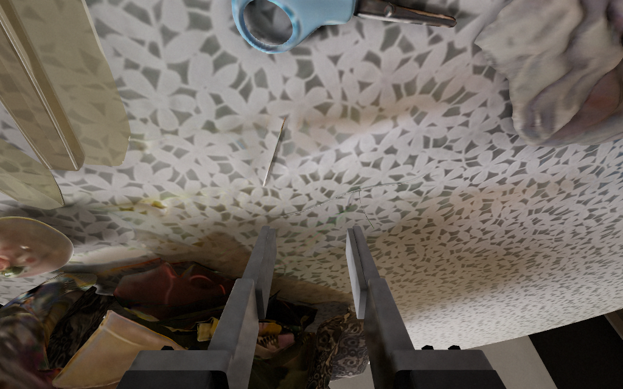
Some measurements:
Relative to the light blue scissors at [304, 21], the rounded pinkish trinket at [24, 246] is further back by 6 centimetres.
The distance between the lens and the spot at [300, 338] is 32 centimetres.
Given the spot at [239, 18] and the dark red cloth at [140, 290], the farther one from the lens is the dark red cloth at [140, 290].
